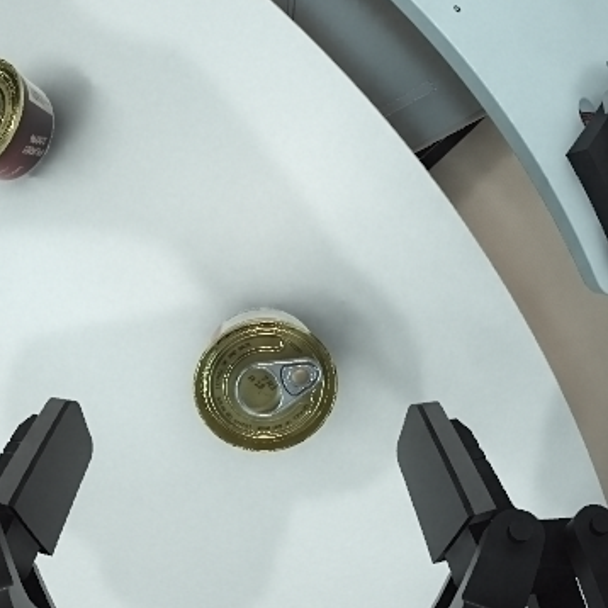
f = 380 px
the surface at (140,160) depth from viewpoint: 0.152m
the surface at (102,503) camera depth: 0.175m
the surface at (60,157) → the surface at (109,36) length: 0.067m
